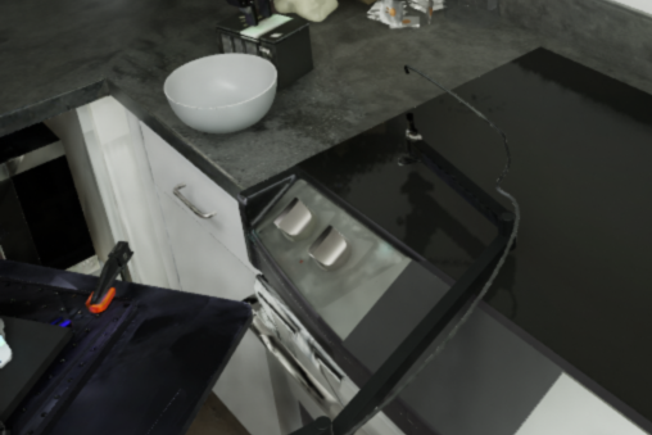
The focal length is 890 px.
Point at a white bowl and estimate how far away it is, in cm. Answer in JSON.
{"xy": [213, 87], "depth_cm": 142.5}
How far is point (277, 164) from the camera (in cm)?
126.8
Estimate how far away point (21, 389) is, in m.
0.98
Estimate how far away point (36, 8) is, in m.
1.77
